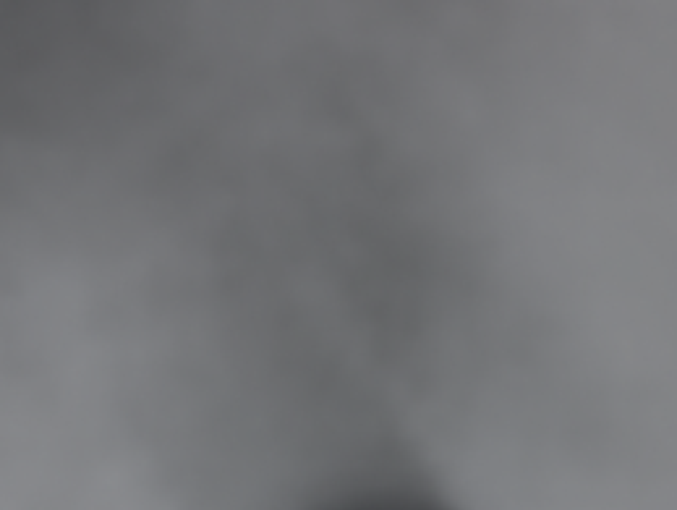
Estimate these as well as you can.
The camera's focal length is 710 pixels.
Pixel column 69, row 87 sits 184 millimetres from the camera.
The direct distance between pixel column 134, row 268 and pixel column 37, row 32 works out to 77 millimetres.
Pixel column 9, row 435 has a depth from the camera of 174 millimetres.
